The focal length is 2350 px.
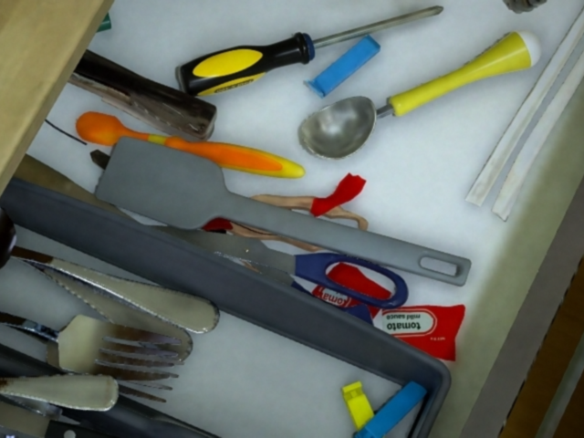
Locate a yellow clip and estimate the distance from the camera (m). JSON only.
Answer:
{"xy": [354, 392], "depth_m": 1.556}

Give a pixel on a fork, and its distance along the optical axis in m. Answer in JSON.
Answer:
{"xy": [80, 336], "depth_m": 1.567}

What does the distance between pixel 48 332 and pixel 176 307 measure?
87mm

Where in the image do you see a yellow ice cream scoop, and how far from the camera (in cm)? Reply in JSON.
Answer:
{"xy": [351, 129], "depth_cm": 163.9}

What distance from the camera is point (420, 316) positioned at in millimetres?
1591

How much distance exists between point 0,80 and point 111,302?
0.668 ft

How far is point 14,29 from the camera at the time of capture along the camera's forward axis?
145.5 centimetres

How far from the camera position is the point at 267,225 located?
1600 mm

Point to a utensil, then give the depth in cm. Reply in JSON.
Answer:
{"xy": [317, 203], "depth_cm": 161.3}

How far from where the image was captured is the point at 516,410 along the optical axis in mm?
2313

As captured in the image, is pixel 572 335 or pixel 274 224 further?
pixel 572 335

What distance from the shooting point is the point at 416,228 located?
161.8cm

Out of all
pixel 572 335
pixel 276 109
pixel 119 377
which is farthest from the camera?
pixel 572 335

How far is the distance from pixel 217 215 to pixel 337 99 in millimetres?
126

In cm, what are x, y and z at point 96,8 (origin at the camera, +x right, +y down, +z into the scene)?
(-12.2, -13.1, 146.2)

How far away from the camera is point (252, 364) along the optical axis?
156.9 cm

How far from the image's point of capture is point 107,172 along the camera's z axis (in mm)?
1614

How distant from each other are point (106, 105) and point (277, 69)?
124mm

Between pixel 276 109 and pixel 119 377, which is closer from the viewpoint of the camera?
pixel 119 377

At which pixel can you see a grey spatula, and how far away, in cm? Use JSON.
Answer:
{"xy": [147, 192], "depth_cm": 160.8}

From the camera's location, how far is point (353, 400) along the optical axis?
1.552m

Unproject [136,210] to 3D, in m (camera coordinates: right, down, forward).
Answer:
(-0.106, -0.006, 1.604)

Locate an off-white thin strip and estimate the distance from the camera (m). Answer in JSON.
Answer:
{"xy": [524, 155], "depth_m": 1.637}
